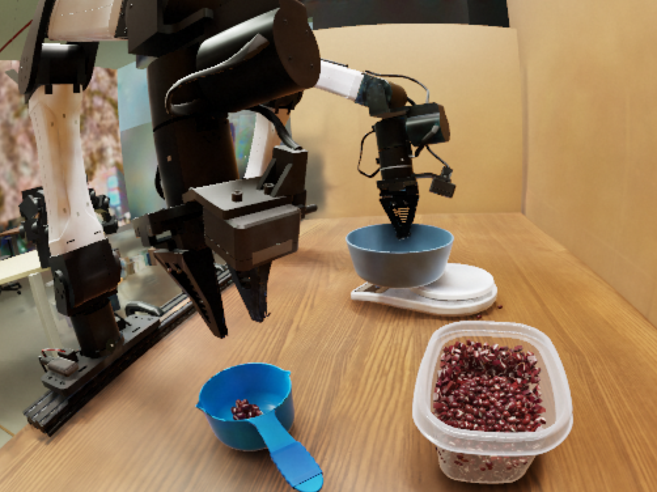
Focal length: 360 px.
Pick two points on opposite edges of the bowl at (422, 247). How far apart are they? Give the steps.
Physical size ~ 14.4 cm
Edge pixels: (350, 256), (448, 256)
Apparent size = 448 - 350 = 98 px
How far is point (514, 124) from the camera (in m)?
1.14
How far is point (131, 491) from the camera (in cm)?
21.7
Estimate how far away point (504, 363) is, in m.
0.31
